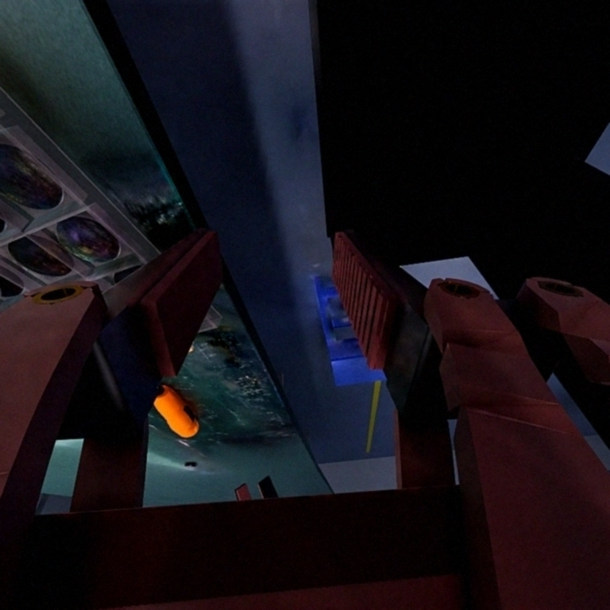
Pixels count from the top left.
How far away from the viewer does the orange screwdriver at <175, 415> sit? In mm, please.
Approximately 480 millimetres.

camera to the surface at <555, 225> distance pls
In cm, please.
It's about 30.2 centimetres away.

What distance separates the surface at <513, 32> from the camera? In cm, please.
About 42.4 centimetres.

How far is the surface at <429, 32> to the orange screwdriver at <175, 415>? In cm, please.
It's about 76.2 centimetres.

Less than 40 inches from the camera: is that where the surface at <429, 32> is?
yes

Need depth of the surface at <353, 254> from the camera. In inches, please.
Roughly 3.1 inches.

